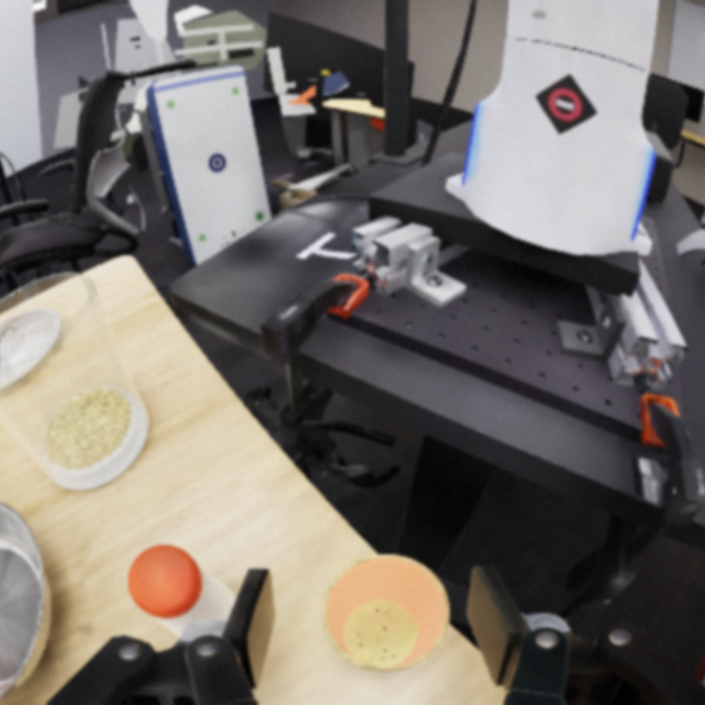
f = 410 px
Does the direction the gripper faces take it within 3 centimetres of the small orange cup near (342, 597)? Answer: yes
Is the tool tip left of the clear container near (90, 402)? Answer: no
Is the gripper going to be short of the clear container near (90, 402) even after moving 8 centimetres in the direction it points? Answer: no
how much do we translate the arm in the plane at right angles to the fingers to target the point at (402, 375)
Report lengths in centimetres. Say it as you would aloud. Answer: three centimetres right and five centimetres up
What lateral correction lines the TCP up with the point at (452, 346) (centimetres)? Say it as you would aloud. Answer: six centimetres right
